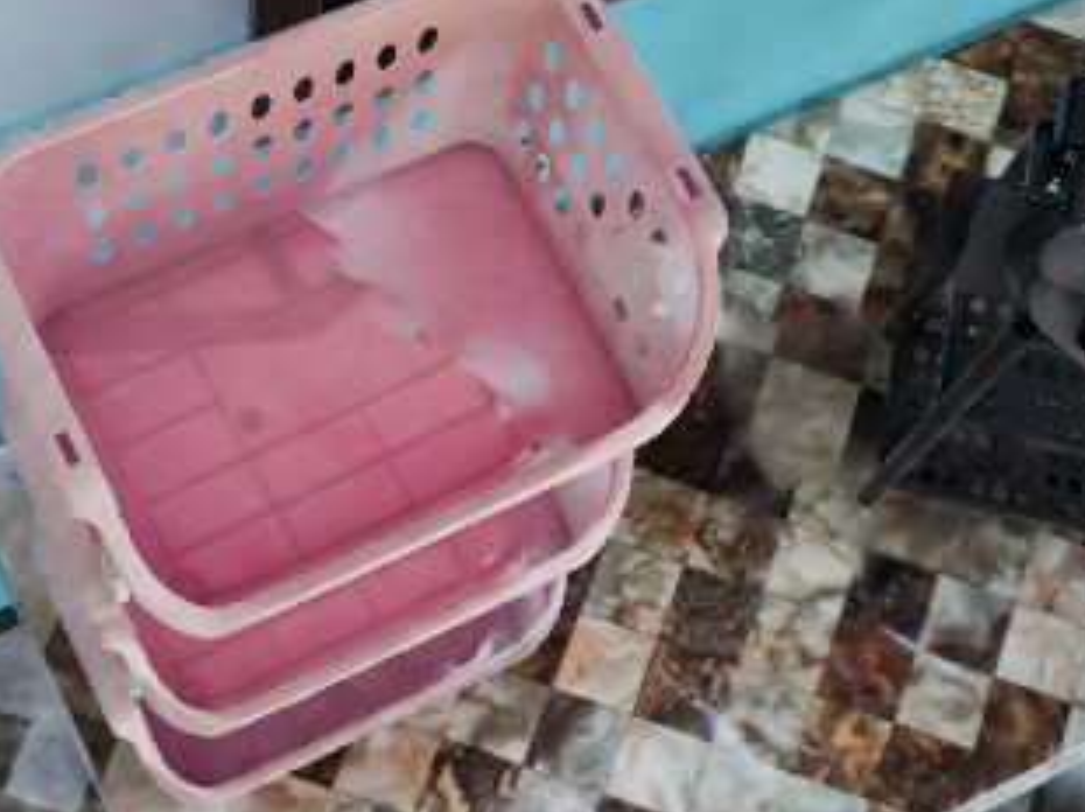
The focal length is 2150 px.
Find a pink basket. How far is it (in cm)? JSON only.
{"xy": [166, 407], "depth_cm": 118.5}
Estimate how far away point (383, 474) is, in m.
1.184
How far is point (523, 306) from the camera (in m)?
1.225
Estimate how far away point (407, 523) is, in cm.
117.6
